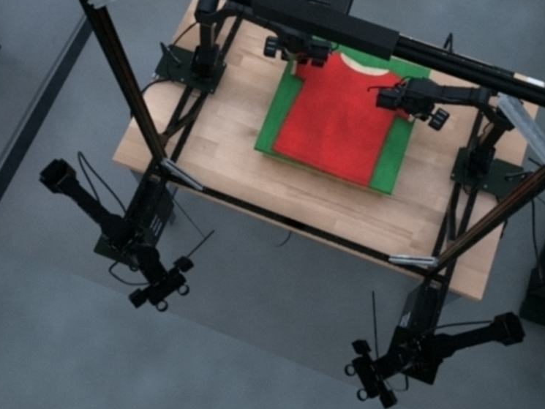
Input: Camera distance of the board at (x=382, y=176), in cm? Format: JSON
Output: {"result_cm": 191}
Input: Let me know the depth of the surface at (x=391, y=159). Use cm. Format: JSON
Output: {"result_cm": 193}
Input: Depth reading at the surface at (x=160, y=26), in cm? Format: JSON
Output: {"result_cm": 304}
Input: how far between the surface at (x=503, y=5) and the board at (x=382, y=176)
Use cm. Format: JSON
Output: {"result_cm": 167}
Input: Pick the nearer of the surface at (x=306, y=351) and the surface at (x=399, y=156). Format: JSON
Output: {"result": "surface at (x=399, y=156)"}
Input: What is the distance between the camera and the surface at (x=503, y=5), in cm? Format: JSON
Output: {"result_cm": 308}
